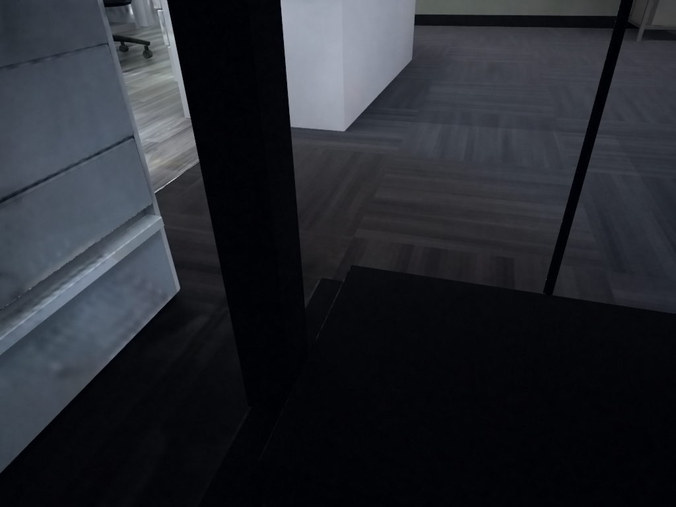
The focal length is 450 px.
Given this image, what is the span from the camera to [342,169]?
1.566 meters

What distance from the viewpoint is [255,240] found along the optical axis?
18.25 inches

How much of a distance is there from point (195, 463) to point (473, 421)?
41.9 centimetres

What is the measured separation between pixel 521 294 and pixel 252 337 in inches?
15.48

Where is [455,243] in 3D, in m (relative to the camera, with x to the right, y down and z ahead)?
(0.300, -0.024, 1.156)

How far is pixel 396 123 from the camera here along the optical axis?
1976 mm

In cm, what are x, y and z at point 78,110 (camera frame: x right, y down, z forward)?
(-38.5, -21.2, 67.3)

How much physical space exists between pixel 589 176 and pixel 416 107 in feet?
3.097

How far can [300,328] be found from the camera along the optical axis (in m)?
0.582

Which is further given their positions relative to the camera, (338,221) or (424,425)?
(338,221)

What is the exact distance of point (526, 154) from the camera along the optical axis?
1.646m

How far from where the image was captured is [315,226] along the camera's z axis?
1244 mm

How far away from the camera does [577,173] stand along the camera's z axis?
617 mm

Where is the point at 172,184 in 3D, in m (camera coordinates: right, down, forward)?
(-0.545, -0.227, 1.496)

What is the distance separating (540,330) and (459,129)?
57.44 inches

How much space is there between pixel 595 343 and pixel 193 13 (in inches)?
22.90

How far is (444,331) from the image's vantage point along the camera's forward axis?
1.985ft

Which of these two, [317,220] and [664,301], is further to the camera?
[317,220]

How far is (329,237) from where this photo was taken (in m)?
1.196

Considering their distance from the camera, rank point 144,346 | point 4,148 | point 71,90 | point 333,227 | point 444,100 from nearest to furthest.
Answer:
point 4,148
point 71,90
point 144,346
point 333,227
point 444,100

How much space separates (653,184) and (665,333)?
1049mm

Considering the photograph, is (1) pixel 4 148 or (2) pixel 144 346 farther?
(2) pixel 144 346

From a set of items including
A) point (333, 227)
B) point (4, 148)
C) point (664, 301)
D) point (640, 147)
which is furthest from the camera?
point (640, 147)
